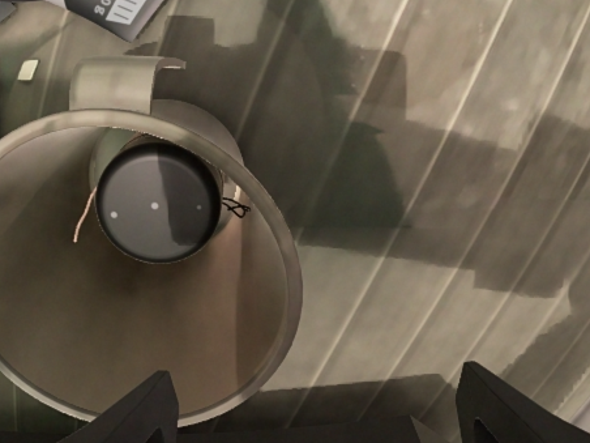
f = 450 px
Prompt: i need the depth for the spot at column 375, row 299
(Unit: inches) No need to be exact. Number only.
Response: 14

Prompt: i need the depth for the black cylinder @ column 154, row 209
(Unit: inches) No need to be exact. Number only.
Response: 9

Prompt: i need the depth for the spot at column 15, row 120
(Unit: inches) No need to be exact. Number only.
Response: 10

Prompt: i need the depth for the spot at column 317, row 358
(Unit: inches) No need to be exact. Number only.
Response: 14

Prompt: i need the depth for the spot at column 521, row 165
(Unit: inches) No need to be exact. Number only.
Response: 12

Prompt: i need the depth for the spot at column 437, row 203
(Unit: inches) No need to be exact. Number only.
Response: 13

